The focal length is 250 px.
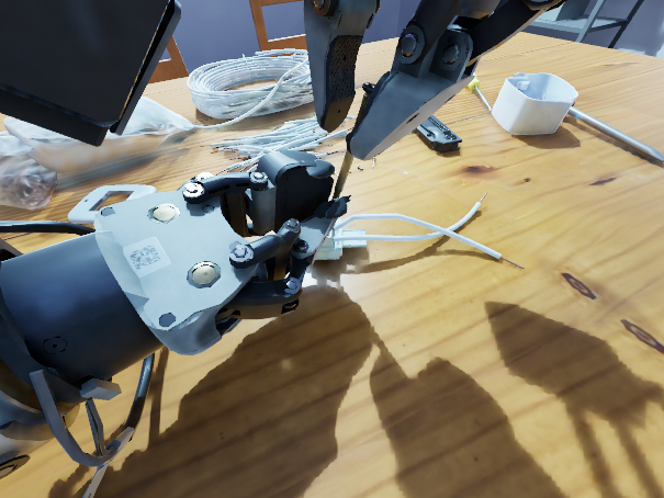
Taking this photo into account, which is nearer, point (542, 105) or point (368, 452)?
point (368, 452)

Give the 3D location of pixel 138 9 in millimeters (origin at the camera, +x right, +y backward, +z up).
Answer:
(-31, -40, 37)

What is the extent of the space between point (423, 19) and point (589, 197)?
293 millimetres

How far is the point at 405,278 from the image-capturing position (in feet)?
0.651

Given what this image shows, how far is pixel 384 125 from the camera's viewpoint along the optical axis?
0.088m

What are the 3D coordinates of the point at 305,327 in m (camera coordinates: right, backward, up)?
(-0.020, -0.175, -0.059)

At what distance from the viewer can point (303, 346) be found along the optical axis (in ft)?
0.543

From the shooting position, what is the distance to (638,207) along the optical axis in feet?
0.782

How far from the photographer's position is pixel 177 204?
0.386 ft

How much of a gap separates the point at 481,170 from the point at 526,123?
0.109 metres

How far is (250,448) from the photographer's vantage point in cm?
12.9

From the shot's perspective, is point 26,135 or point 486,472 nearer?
point 486,472

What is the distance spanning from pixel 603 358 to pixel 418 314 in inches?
4.39

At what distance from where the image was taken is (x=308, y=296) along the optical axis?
19.1 centimetres

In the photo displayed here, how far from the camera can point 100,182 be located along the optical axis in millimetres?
317

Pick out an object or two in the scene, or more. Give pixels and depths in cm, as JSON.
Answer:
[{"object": "white cable coil", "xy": [290, 98], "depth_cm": 40.7}, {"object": "white socket housing box", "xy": [515, 104], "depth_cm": 32.8}, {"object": "white socket module", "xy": [327, 249], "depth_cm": 20.1}]

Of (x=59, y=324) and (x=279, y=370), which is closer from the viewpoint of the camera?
(x=59, y=324)

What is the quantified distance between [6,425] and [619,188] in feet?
1.468
